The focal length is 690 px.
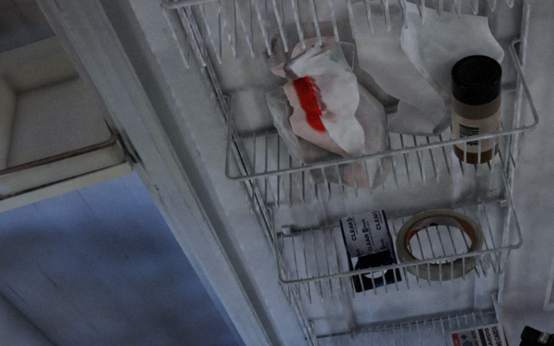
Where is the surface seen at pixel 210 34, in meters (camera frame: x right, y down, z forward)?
(-0.049, -0.102, 0.519)

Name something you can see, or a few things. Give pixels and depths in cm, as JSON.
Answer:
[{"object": "white tray", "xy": [8, 169], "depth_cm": 82.0}]

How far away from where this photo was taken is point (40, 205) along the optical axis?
4.243ft

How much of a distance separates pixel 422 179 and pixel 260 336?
65.0cm

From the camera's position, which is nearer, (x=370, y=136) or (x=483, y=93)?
(x=483, y=93)

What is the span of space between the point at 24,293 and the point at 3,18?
26.82 inches

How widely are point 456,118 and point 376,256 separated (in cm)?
26.3

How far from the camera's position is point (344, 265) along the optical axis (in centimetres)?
99.6

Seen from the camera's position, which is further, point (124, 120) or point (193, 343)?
point (193, 343)

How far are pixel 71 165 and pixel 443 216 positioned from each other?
45.5 centimetres

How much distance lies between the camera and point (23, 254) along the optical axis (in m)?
1.384

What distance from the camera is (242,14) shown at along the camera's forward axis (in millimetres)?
646

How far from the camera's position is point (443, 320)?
3.625ft

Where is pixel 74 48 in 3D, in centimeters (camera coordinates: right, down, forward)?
(-20.8, -12.8, 72.6)

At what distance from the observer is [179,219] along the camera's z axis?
0.931 metres

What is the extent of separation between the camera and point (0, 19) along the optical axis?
3.310 ft

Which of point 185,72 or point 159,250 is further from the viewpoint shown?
point 159,250

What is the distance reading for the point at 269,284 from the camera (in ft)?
3.300
